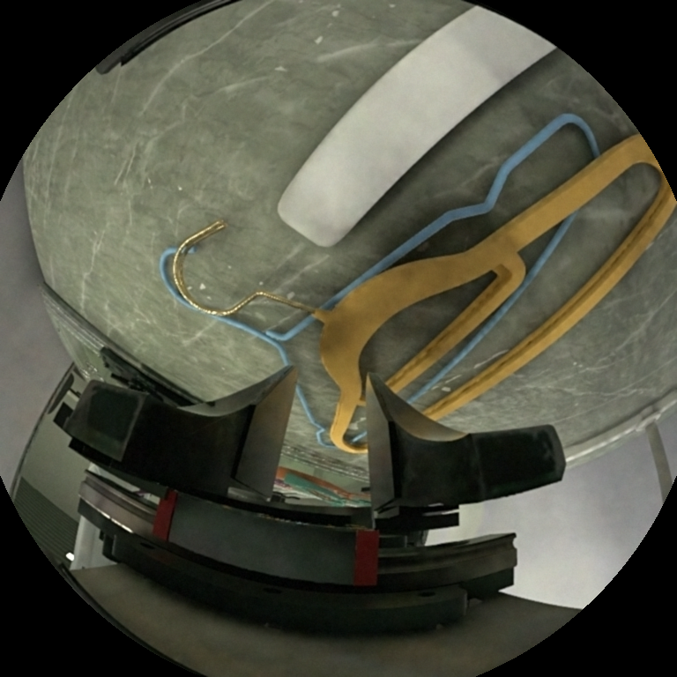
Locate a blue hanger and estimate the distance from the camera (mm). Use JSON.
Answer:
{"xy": [435, 224], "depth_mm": 91}

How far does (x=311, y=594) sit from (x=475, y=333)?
0.161 meters

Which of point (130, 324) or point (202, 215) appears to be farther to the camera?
point (130, 324)

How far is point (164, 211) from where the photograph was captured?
4.55 inches

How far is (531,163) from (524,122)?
2.0cm

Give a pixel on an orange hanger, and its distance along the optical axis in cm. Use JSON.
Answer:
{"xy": [315, 479], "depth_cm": 51.6}

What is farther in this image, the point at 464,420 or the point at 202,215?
the point at 464,420

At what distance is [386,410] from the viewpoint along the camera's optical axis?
92 millimetres

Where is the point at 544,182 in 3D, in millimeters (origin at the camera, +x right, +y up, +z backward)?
(95, 72, -72)

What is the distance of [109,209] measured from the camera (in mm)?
113

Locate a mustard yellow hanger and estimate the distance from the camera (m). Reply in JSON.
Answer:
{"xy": [448, 270], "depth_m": 0.098}

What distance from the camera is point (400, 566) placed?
2.5 cm

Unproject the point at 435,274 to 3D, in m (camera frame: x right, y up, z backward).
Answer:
(0.042, 0.028, -0.101)

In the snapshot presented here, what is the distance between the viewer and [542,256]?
92mm

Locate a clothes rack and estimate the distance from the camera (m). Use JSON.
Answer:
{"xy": [354, 178], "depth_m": 0.078}

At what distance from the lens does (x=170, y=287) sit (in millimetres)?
158

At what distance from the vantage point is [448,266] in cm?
9.7

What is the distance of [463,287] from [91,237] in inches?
11.58

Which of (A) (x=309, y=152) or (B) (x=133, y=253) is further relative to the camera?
(B) (x=133, y=253)

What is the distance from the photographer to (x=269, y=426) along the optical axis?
0.102 metres

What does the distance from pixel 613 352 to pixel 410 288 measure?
21.3cm
